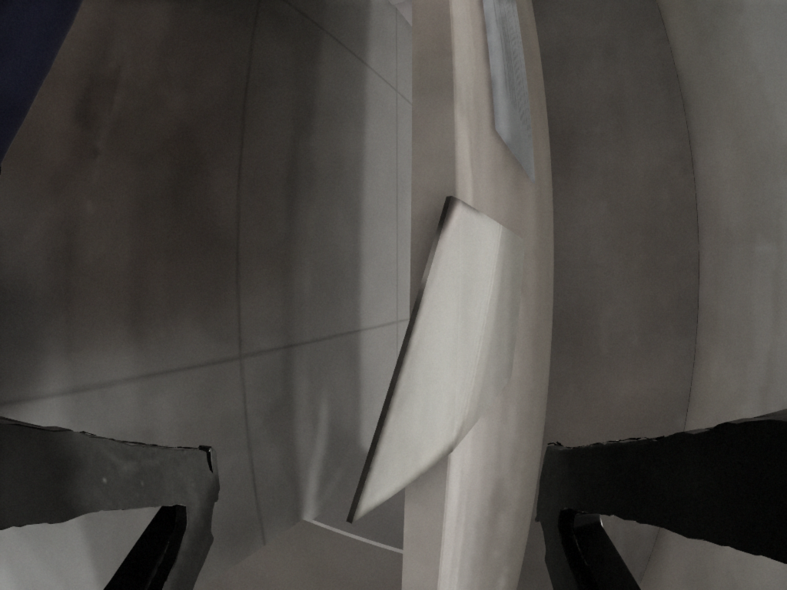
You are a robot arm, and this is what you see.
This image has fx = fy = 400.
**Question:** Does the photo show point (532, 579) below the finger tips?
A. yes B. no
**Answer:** A.

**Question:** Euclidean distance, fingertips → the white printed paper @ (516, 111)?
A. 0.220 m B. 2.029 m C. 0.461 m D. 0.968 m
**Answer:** A.

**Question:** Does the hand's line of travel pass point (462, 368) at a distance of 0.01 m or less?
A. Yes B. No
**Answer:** B.

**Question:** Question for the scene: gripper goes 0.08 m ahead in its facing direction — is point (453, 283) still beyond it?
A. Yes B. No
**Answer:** B.

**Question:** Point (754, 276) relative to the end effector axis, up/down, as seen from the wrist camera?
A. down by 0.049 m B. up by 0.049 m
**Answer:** B.

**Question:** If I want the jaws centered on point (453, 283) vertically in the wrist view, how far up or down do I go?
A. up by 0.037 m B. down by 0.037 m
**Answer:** A.

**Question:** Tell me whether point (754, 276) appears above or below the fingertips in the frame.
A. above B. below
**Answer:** A.

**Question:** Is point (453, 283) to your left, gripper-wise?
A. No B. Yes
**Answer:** A.

